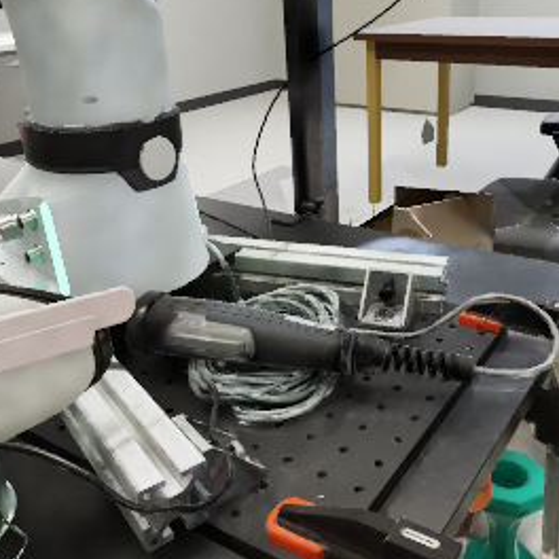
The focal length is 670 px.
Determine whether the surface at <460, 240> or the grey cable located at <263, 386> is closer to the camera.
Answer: The grey cable located at <263, 386>.
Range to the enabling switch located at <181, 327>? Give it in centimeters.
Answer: 49.3 cm.
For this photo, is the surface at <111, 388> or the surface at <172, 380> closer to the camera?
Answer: The surface at <111, 388>.
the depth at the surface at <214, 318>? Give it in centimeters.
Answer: 49.2 cm.
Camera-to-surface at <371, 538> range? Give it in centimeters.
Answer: 33.8 cm.
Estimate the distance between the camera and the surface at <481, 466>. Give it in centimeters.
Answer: 42.7 cm.
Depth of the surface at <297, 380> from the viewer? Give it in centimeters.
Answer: 48.5 cm.
